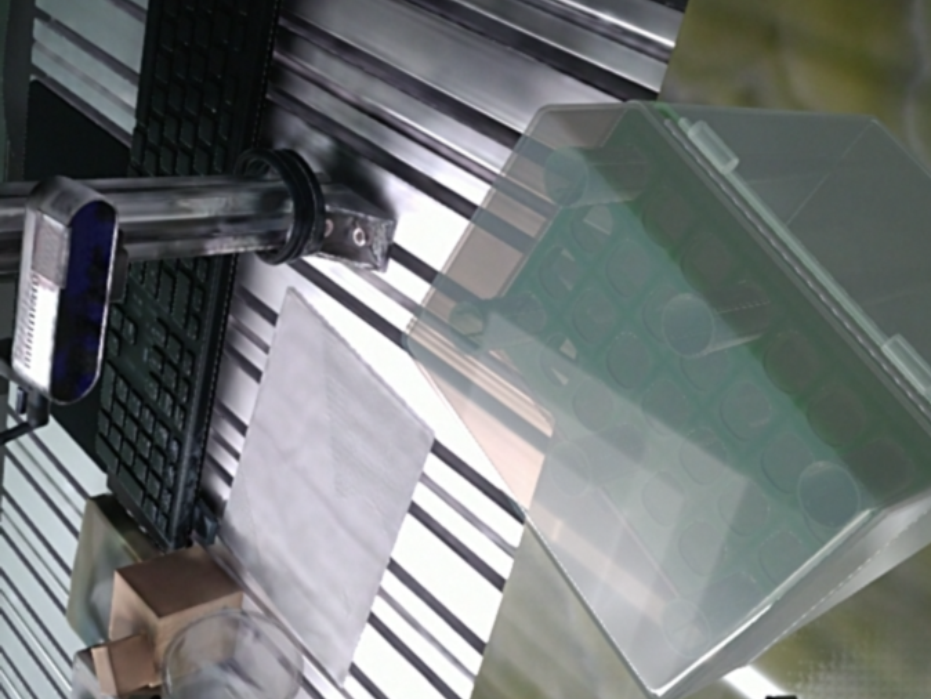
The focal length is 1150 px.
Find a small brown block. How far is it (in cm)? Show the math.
Position in the image: (137, 669)
Endpoints: (96, 671), (151, 659)
Span in the image = √((151 - 96)² + (671 - 659)²) = 56 px
Actual span ≈ 3.2 cm
Depth = focal length × actual span / span in the image = 1150 × 3.2 / 56 = 65.7 cm
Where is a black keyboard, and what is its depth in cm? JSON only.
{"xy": [160, 477], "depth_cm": 72.7}
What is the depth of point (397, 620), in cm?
61.6
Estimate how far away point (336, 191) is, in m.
0.580
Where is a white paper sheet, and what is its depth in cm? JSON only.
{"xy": [352, 477], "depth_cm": 62.0}
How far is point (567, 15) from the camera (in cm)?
47.5
